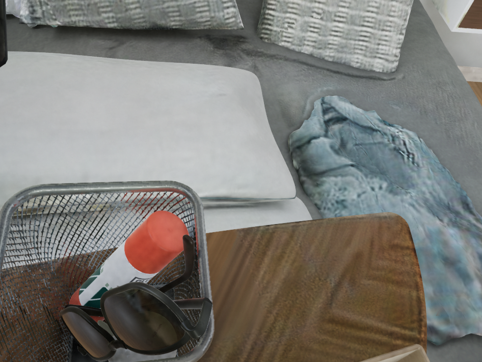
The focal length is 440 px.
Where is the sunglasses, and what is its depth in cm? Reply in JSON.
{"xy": [127, 320], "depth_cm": 20.4}
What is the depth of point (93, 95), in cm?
72.0
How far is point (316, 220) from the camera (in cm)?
37.8
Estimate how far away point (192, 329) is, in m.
0.183
